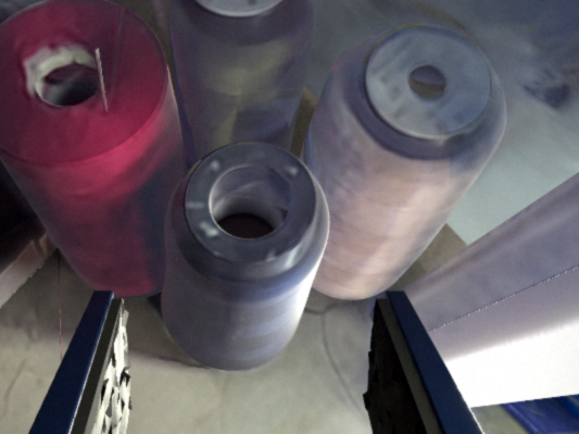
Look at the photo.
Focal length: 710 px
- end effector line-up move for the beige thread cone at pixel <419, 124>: right by 3.8 centimetres, then up by 3.7 centimetres
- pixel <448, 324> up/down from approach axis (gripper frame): down by 2.7 centimetres
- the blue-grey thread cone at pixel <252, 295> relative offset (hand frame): right by 0.1 centimetres, then up by 0.3 centimetres, then forward by 1.8 centimetres
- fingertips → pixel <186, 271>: 2.6 centimetres
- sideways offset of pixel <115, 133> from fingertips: left by 2.8 centimetres
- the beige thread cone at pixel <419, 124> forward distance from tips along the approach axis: 3.3 centimetres
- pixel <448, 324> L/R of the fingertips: right
